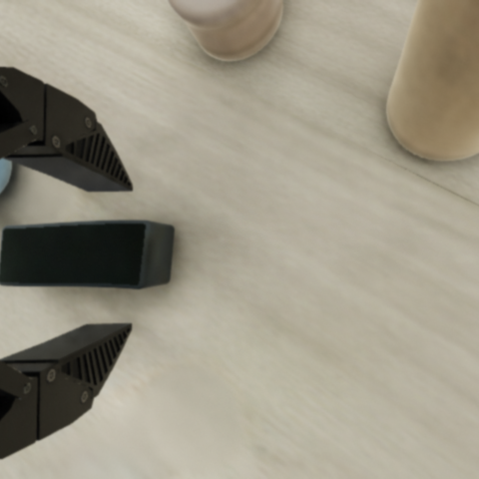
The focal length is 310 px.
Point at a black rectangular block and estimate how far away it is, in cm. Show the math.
Position in the image: (53, 243)
Opposite edges: (0, 251), (172, 255)
Span in pixels = sqrt((172 - 0)**2 + (255 - 251)**2) = 172 px
Physical span ~ 12.0 cm
Depth = focal length * physical span / span in pixels = 310 * 12.0 / 172 = 21.6 cm
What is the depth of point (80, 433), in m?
0.229
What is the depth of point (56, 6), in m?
0.253
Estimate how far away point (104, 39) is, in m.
0.239
